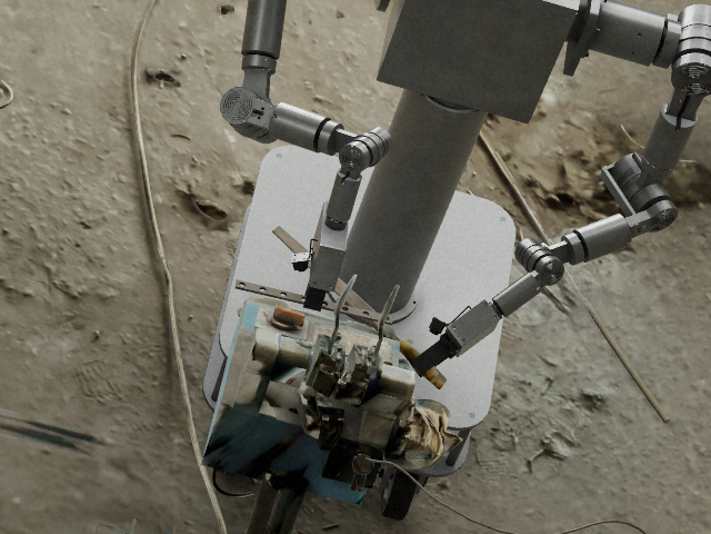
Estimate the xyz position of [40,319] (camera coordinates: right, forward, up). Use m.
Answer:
(-0.651, 5.394, -0.109)

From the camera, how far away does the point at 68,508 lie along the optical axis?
512.1 cm

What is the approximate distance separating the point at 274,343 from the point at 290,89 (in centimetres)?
183.1

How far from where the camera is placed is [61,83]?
5815mm

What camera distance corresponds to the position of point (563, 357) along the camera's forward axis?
5665 millimetres

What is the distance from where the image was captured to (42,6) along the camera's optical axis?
19.529 feet

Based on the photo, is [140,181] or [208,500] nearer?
[208,500]

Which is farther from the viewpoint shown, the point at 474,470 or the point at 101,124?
the point at 101,124

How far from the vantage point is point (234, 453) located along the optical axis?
435.5cm

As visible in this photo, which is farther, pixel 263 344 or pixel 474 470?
pixel 474 470

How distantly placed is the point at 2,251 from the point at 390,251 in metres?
0.985

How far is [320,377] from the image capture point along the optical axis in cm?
419.8

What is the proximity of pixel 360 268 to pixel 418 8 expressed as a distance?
0.715 meters

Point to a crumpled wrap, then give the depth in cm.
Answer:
(427, 436), 430.9 cm

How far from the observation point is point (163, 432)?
5.291 meters

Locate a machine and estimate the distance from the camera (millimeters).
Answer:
(354, 393), 4225 millimeters

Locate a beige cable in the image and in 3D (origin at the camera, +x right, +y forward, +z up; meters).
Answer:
(181,368), at (-0.358, 5.369, -0.209)

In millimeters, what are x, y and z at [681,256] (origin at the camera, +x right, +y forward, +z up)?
(742, 5939, 24)

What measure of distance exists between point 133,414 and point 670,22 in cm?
146.8

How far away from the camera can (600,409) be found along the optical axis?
5602 millimetres

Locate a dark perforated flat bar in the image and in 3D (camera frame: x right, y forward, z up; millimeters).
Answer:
(256, 288), at (-168, 4417, -37)
